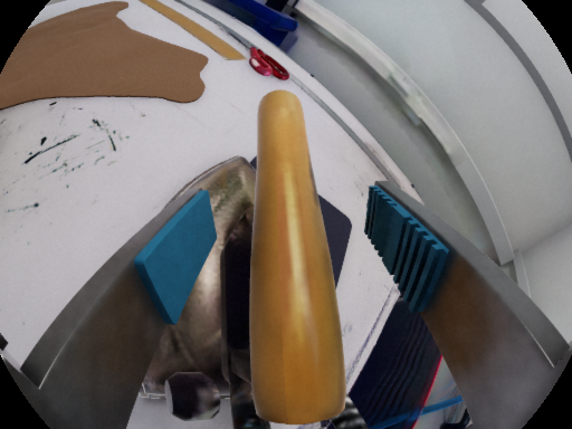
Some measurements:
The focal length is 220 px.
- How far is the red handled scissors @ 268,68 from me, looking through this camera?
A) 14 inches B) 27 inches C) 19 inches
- A
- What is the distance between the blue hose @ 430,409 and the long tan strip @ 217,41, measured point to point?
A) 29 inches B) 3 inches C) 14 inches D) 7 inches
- A
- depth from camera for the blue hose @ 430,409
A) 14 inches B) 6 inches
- B
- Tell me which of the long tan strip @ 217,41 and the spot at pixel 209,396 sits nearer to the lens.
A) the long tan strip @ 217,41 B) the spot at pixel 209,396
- B
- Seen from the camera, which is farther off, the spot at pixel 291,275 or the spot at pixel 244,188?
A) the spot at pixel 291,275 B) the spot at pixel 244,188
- B
